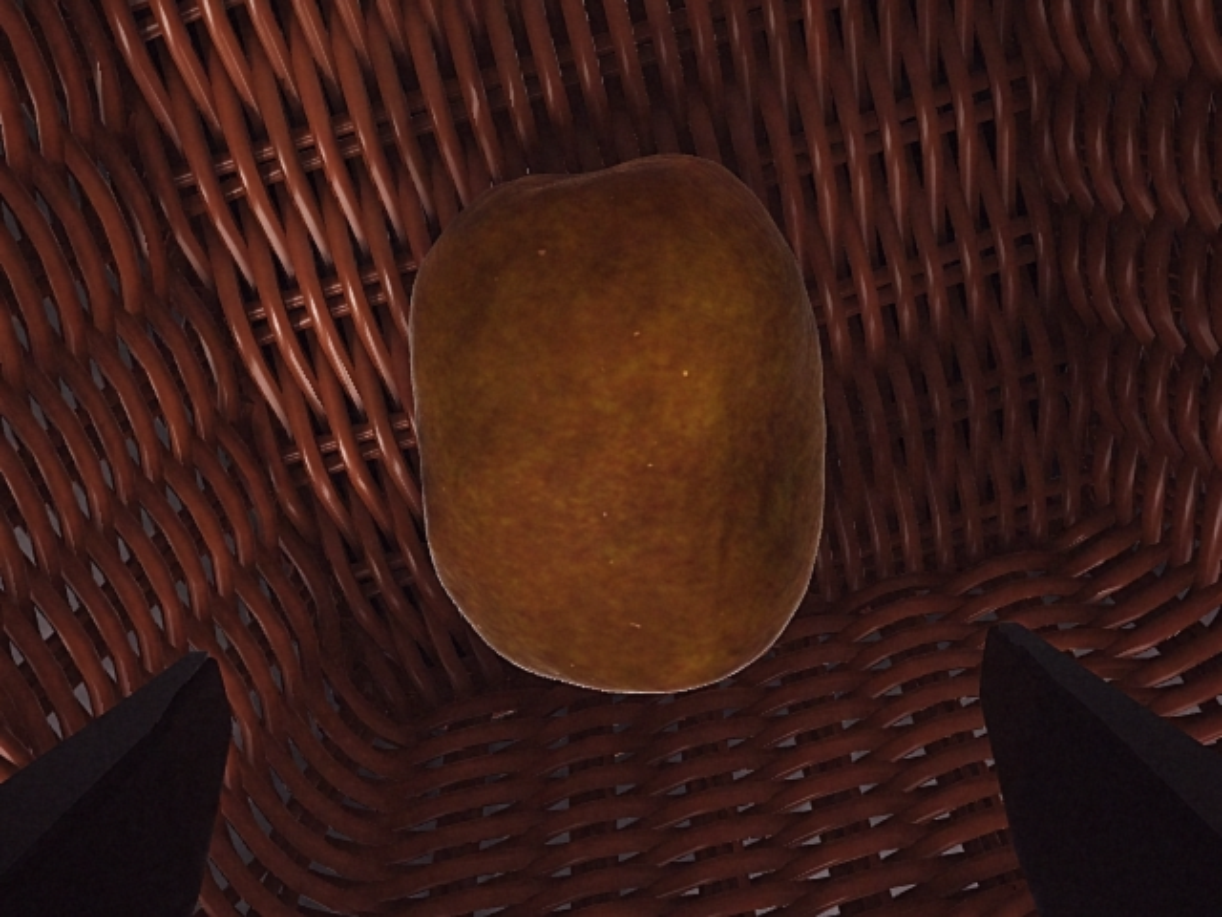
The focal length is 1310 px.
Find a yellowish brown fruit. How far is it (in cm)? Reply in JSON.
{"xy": [531, 331], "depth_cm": 15.1}
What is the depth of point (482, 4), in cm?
17.9
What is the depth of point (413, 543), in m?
0.20
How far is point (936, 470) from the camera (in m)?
0.21
